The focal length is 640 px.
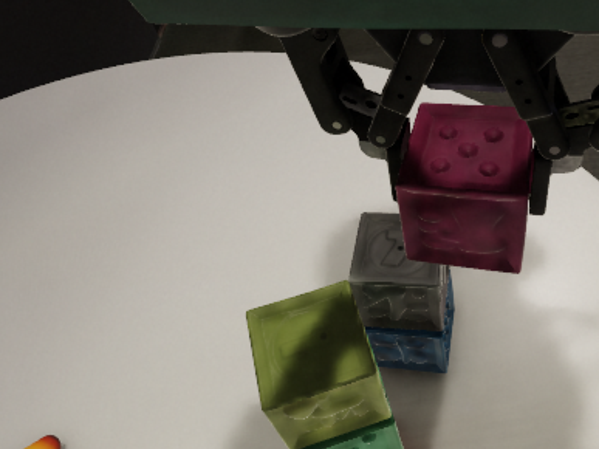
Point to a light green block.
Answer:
(291,356)

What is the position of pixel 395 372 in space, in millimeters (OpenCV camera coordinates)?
(69, 105, 452)

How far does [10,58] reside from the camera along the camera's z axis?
1.488 meters

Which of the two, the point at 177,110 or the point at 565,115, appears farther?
the point at 177,110

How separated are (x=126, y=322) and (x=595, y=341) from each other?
1.184 feet

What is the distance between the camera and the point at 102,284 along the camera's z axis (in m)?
0.571

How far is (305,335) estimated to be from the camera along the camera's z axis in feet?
0.999

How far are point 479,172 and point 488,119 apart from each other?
32mm

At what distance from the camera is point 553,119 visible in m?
0.227

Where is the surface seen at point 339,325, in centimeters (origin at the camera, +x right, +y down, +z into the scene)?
(2.0, 4.8, 30.4)

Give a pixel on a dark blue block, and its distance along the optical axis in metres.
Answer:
(393,342), 0.427 metres

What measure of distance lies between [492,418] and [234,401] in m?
0.181

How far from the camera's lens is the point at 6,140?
739 millimetres

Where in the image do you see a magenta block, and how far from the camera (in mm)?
[460,169], 264 mm

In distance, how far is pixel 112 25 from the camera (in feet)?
6.260

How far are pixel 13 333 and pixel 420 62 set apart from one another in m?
0.461

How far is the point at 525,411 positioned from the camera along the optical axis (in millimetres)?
411

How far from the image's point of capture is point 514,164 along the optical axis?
25.9cm

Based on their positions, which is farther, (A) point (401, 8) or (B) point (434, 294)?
(B) point (434, 294)

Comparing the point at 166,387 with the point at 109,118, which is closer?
the point at 166,387
